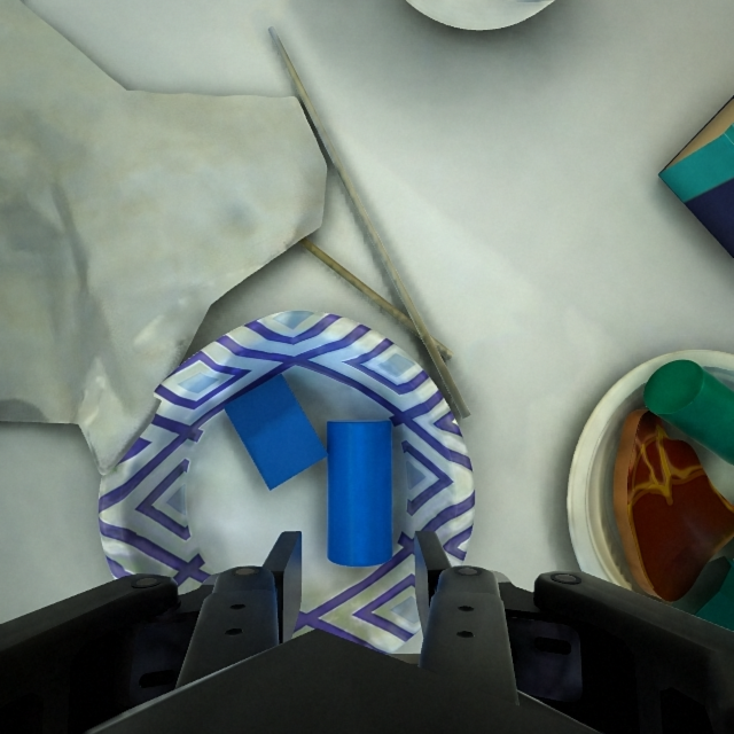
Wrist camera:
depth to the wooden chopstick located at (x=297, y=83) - 249 mm
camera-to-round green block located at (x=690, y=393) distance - 229 mm
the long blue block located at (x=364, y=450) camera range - 216 mm
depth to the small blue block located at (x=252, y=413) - 223 mm
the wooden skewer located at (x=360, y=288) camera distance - 248 mm
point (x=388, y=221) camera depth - 256 mm
